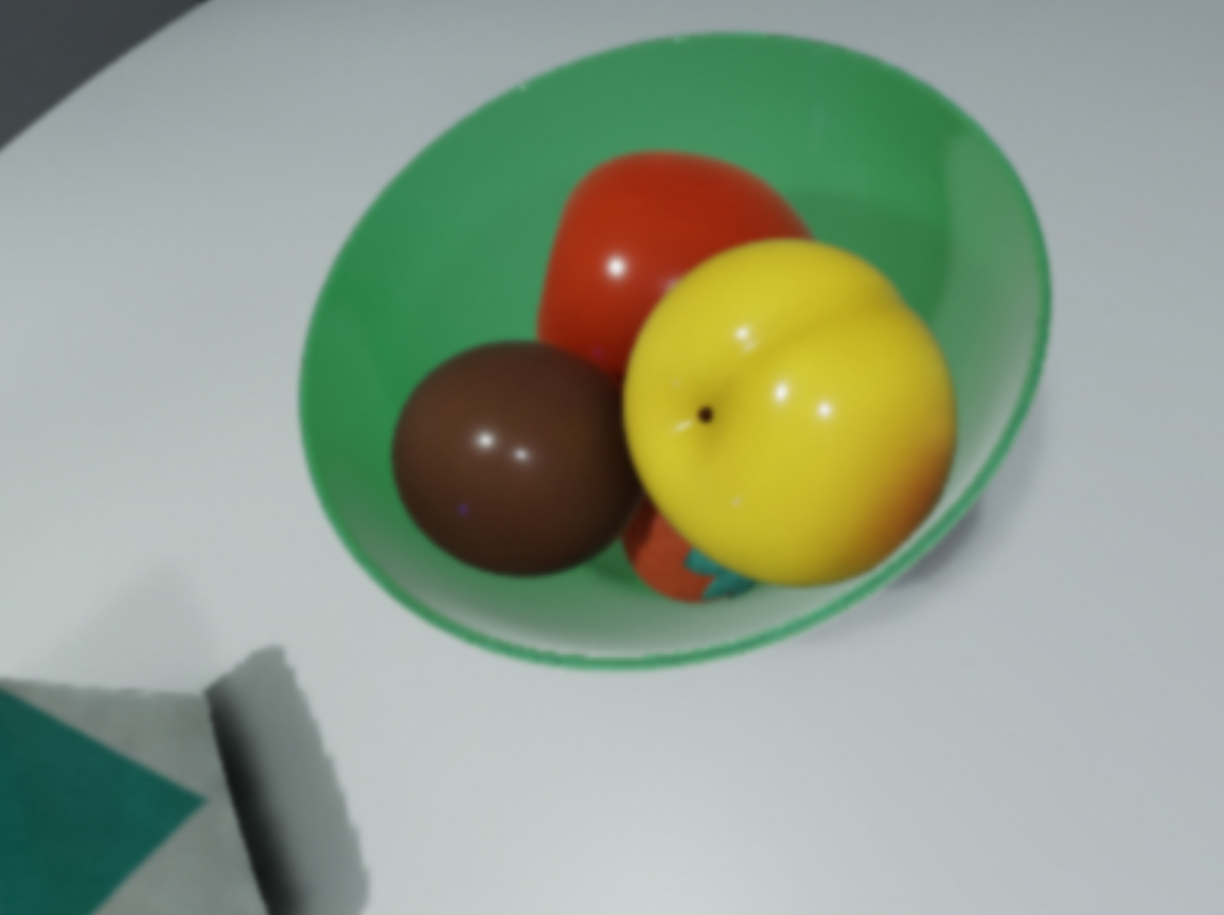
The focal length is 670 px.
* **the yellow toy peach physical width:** 56mm.
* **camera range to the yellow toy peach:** 98mm.
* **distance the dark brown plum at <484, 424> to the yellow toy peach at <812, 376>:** 62mm.
